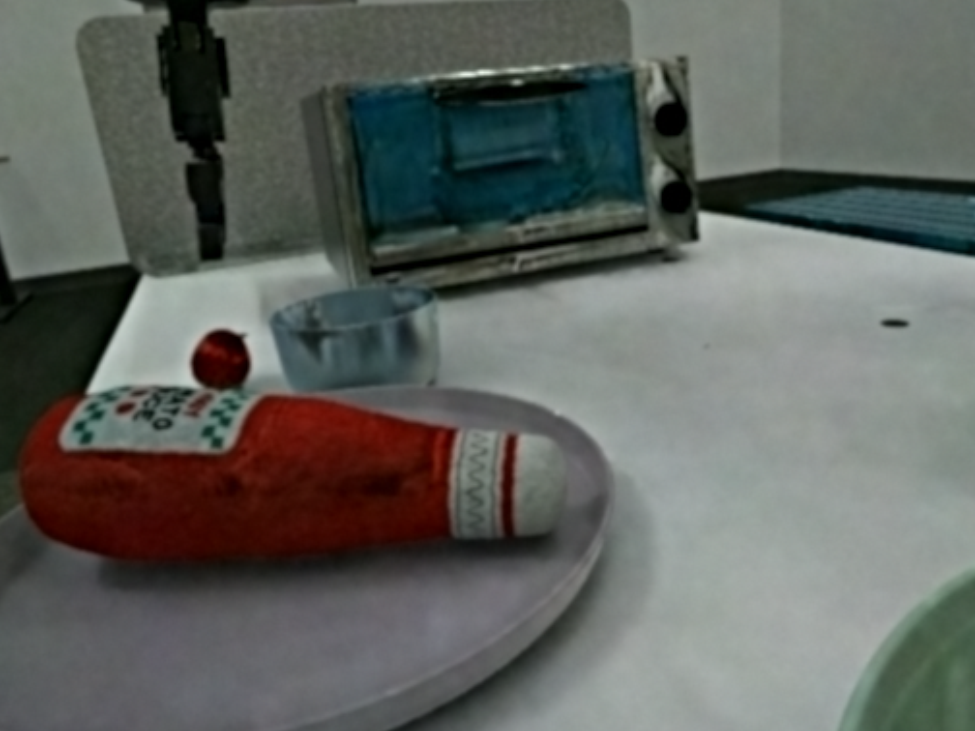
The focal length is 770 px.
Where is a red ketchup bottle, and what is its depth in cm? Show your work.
Position in the image: (194, 474)
Edges: (19, 472), (566, 472)
Size in the image = 566 − 19 = 547 px
True size ≈ 21.2 cm
Distance = focal length × true size ÷ size in the image = 770 × 21.2 ÷ 547 = 29.8 cm
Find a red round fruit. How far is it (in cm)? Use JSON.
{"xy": [225, 350], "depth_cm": 52.9}
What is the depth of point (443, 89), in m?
0.717
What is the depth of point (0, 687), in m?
0.263
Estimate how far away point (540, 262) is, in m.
0.782
